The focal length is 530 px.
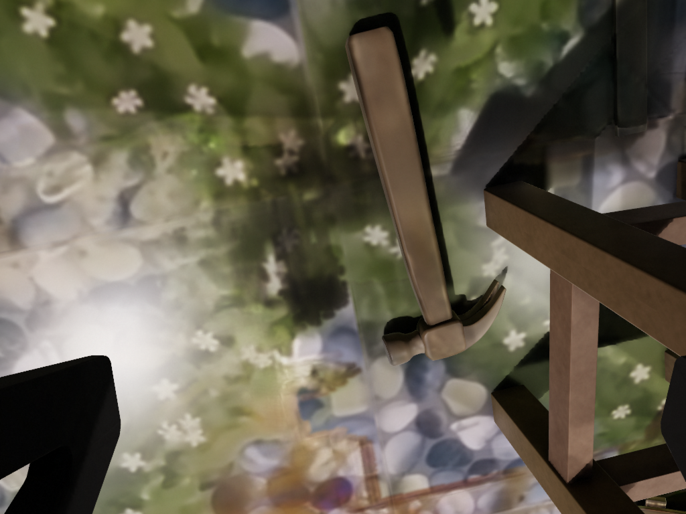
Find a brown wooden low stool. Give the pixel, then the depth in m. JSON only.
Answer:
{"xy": [595, 258], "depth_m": 0.311}

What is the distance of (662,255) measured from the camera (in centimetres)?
28.2

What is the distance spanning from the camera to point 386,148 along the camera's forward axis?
0.419 meters

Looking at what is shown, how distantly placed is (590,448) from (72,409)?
410 mm

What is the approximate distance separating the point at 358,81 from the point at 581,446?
12.55 inches

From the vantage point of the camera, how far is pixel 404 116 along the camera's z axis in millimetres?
414

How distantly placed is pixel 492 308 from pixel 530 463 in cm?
13.8

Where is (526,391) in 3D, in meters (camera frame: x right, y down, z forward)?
(0.182, 0.133, 0.528)

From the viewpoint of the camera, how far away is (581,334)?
0.361 metres

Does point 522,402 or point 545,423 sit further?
point 522,402

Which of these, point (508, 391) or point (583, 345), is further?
point (508, 391)

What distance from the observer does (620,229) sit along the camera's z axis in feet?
1.066

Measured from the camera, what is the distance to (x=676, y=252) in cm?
28.2

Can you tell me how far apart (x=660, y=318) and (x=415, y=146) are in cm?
22.2

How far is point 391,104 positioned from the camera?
40.9cm

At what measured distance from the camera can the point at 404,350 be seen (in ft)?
1.560

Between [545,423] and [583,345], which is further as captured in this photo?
[545,423]

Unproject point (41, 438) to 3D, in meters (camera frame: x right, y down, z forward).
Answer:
(-0.036, 0.022, 0.064)
